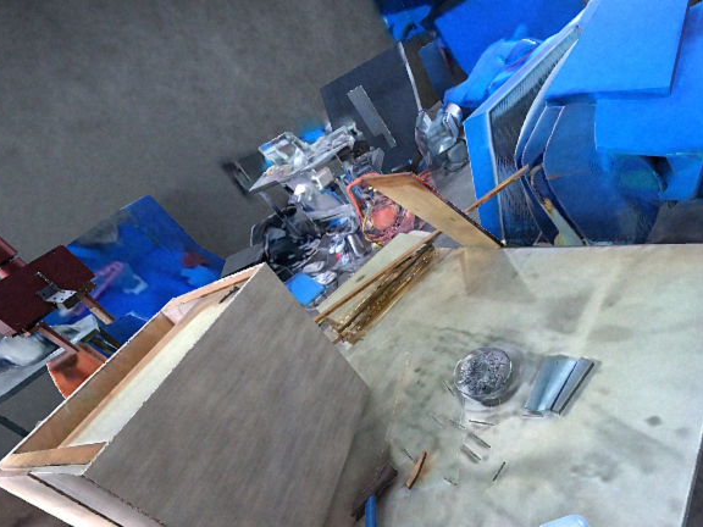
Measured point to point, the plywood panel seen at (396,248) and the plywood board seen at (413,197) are 32.2 cm apart.
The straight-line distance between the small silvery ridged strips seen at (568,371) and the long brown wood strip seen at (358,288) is 65.4 cm.
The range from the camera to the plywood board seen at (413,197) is 96.4 cm.
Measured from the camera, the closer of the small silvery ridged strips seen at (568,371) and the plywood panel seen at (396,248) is the small silvery ridged strips.
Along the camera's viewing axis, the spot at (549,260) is 89.3 cm out.
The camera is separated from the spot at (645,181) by 133.8 cm.
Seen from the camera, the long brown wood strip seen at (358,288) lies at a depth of 115.6 cm.
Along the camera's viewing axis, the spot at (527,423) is 60.5 cm out.
